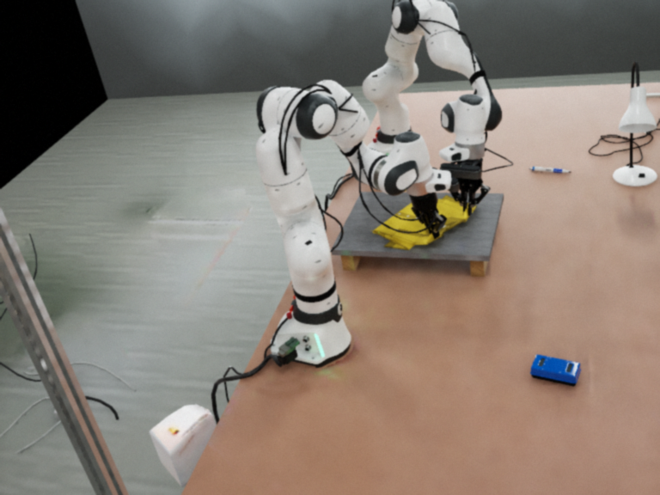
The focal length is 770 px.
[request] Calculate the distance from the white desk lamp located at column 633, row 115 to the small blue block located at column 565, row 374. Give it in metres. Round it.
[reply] 0.9 m
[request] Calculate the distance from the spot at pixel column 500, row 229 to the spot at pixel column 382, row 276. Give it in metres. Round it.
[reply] 0.4 m
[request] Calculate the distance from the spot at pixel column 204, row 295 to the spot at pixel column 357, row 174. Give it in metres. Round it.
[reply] 1.8 m
